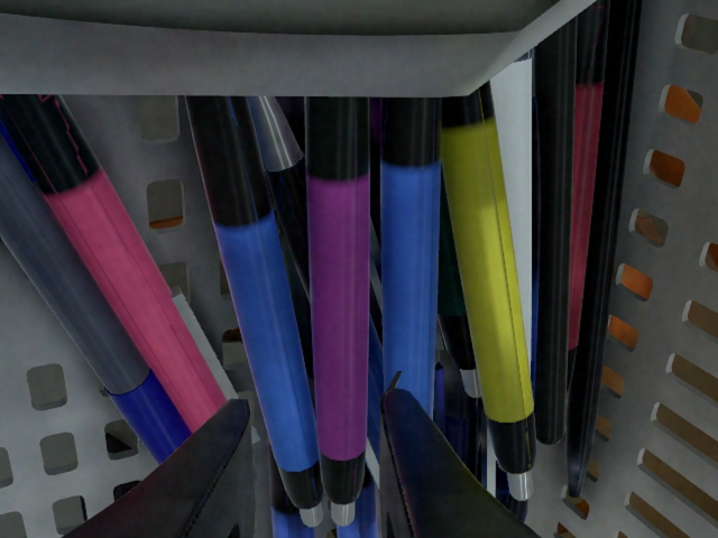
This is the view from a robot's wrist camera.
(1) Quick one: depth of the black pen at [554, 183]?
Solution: 6.3 inches
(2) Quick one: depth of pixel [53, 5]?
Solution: 1.0 inches
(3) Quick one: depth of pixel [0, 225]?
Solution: 5.1 inches
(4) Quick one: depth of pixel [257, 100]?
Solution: 5.1 inches
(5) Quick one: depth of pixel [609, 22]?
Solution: 6.3 inches
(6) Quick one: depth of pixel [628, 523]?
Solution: 7.9 inches
